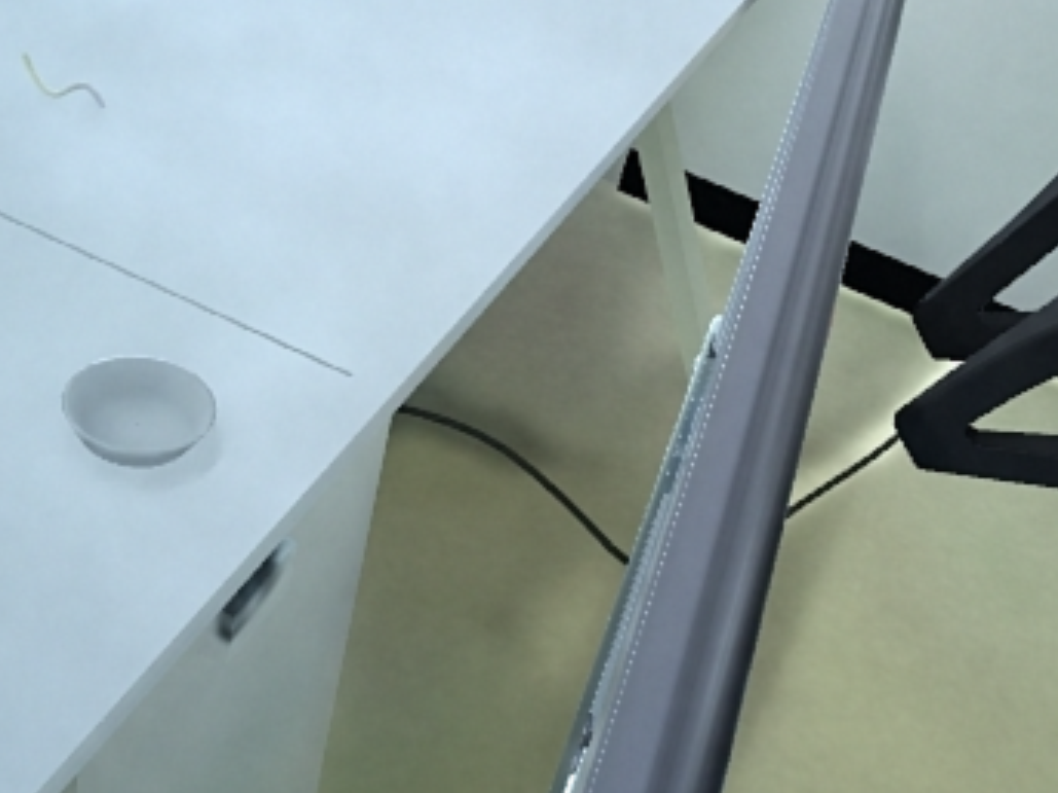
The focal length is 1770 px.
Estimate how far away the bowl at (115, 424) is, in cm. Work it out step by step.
Real size ~ 9.8 cm
Edges: (62, 411), (215, 411)
Apparent size = 215 - 62 = 153 px
Depth = focal length * real size / apparent size = 1770 * 9.8 / 153 = 113.4 cm
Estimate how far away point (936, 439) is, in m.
0.378
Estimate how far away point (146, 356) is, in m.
1.198
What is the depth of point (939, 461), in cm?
38.1
